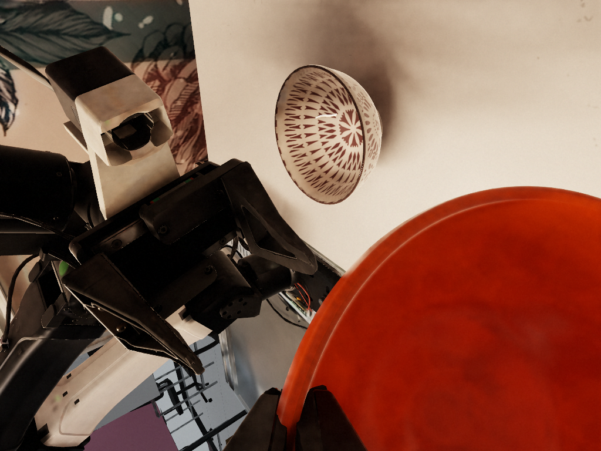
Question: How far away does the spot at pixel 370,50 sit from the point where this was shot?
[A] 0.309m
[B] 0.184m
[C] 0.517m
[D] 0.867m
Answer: A

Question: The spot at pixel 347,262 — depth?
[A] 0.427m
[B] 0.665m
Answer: A

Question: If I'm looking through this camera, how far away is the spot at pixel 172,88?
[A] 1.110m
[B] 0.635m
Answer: B

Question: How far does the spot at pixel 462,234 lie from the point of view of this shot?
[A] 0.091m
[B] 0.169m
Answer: A

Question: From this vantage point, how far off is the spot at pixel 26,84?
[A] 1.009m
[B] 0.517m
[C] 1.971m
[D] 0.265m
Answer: B

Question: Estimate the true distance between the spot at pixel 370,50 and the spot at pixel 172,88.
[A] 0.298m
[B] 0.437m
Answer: B

